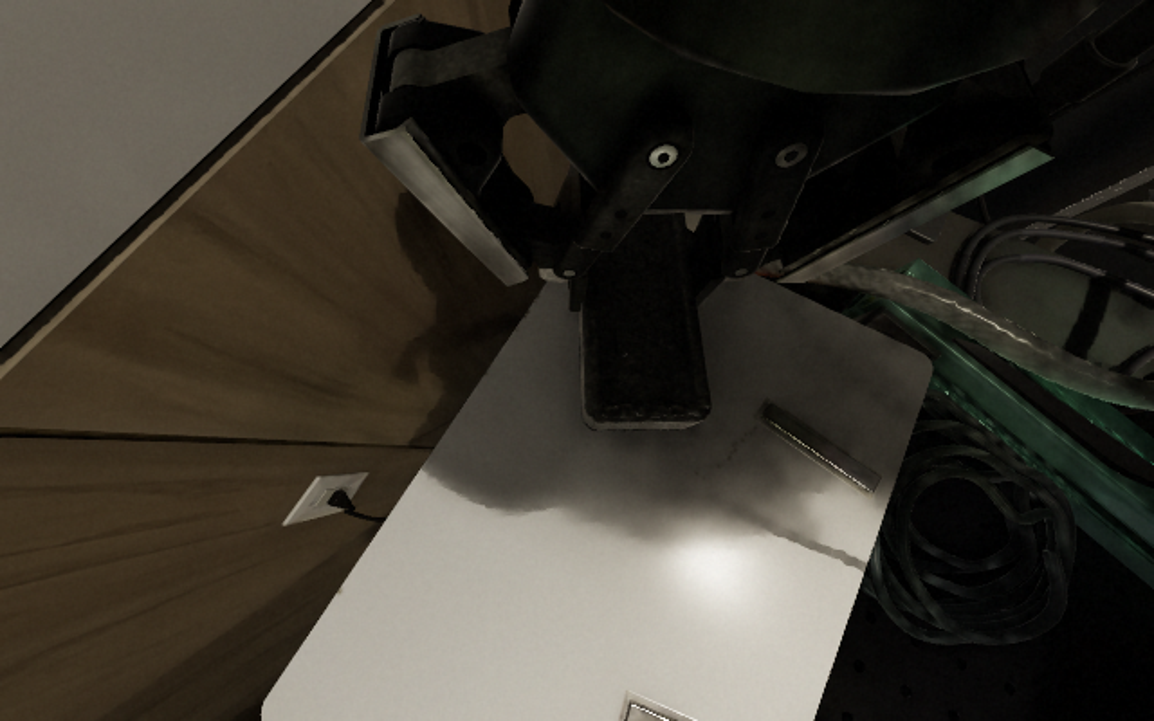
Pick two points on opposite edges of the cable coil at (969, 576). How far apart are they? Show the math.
Actual span ≈ 11.6 cm
Edges: (946, 645), (1013, 449)
Span in pixels = √((1013 − 946)² + (645 − 449)²) = 207 px
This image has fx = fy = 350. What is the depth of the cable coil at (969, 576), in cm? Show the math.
Distance = focal length × actual span / span in pixels = 350 × 11.6 / 207 = 19.6 cm
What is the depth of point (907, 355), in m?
0.181
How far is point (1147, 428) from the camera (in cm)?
23.4
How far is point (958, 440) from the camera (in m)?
0.215
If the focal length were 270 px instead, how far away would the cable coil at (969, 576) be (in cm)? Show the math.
Distance = focal length × actual span / span in pixels = 270 × 11.6 / 207 = 15.1 cm
